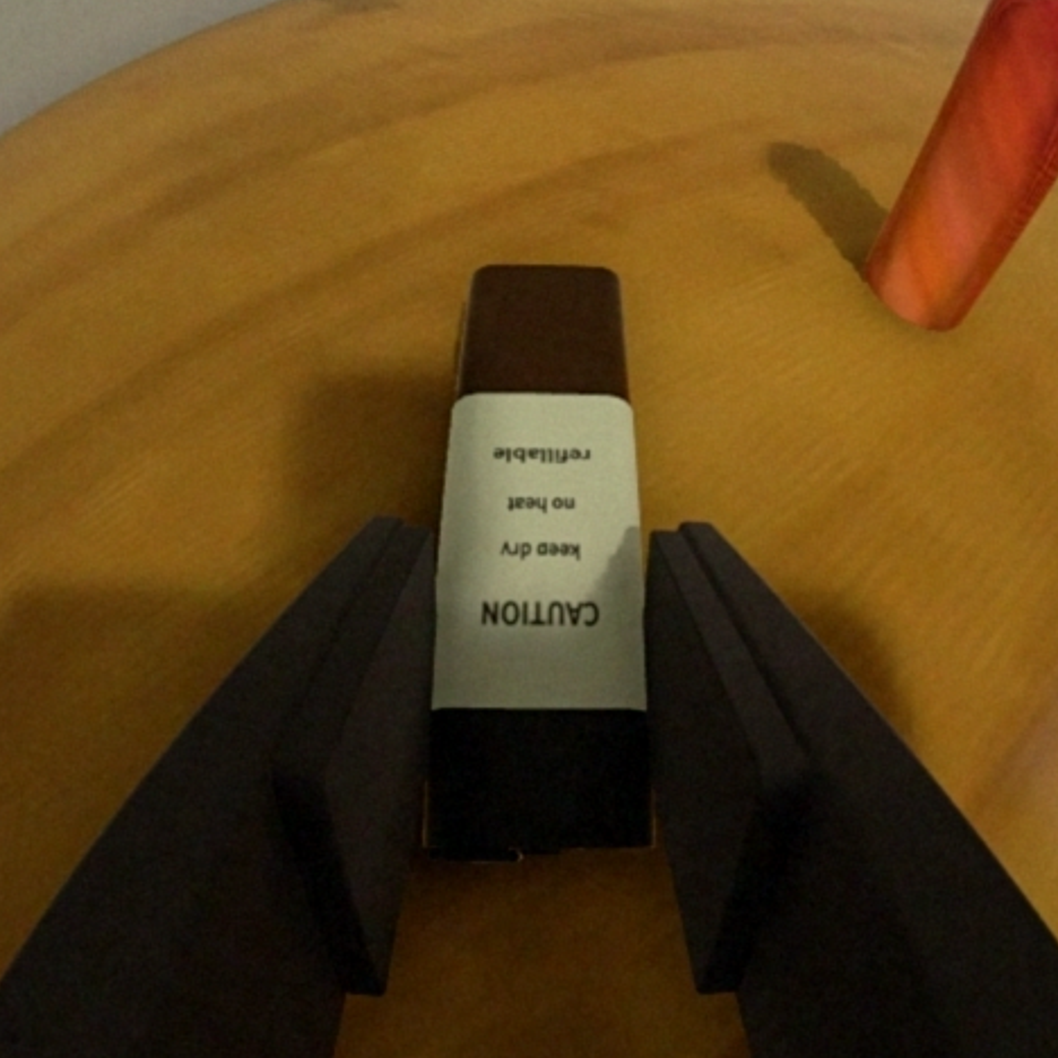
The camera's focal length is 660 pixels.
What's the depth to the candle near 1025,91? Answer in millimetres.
Around 66 millimetres.
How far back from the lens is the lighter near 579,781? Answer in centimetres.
I'd say 6.5 centimetres.
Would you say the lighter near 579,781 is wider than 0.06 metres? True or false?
False.
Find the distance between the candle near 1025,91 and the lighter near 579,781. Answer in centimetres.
Roughly 12.3 centimetres in a straight line.
